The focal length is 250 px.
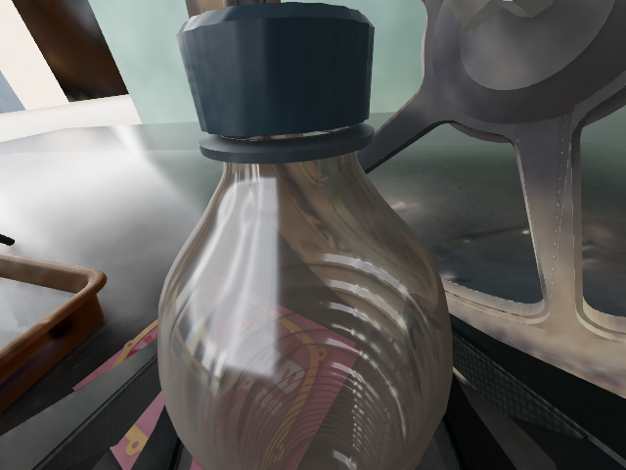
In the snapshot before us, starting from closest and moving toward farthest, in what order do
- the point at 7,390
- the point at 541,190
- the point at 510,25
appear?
the point at 510,25 < the point at 541,190 < the point at 7,390

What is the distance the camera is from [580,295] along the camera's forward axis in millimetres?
166

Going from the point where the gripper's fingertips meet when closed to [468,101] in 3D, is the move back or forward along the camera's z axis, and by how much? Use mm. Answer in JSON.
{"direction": "forward", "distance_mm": 43}

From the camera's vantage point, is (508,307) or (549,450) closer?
(549,450)

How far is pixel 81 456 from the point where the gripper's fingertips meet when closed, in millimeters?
66

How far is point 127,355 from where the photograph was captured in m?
0.31

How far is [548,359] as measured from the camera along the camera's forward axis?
0.605 feet

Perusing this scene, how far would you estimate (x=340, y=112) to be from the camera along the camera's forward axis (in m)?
0.04

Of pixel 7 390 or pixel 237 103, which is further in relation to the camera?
pixel 7 390

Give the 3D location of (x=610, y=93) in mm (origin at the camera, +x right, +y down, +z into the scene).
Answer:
(134, -63, 111)

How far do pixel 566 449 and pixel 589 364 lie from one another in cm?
20.4

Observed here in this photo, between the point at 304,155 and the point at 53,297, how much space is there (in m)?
0.52

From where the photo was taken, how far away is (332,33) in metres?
0.03

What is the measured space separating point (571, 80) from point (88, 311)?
0.51 metres

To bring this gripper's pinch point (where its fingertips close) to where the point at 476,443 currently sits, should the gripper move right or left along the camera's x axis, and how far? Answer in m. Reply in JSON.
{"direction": "right", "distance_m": 0.048}

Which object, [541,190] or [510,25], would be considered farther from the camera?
[541,190]

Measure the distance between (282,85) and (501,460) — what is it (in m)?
0.10

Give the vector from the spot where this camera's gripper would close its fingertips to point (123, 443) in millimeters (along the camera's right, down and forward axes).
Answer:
(-180, 169, 142)

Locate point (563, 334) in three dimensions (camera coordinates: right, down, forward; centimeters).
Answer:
(18.5, 7.3, 18.1)

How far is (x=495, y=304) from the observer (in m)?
0.22

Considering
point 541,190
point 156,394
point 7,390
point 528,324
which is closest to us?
point 156,394

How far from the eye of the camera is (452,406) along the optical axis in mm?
75

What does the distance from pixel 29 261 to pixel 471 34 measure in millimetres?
594

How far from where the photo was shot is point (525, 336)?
19.5cm

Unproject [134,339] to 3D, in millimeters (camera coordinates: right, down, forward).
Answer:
(-240, 140, 332)

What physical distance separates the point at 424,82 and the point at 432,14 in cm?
3.2

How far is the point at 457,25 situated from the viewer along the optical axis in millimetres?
121
